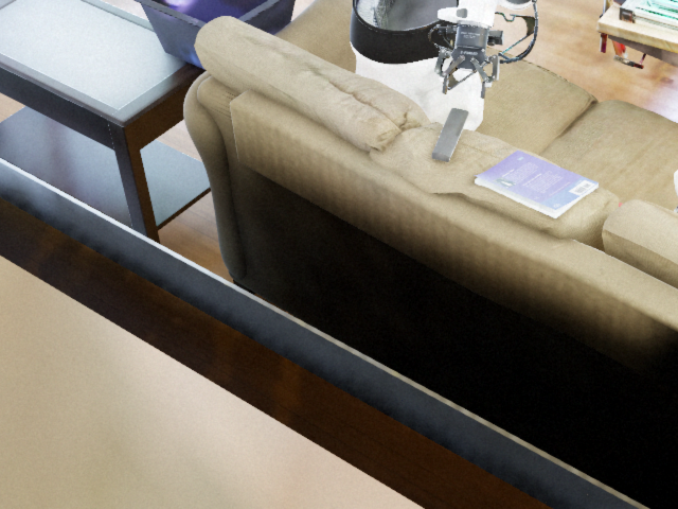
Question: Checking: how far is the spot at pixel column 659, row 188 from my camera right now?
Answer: 3.64 meters.

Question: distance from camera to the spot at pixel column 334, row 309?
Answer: Approximately 3.78 meters.

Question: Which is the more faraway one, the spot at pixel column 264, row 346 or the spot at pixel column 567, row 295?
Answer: I'd go with the spot at pixel column 264, row 346.

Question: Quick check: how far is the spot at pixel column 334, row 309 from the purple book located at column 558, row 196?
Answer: 0.93 meters

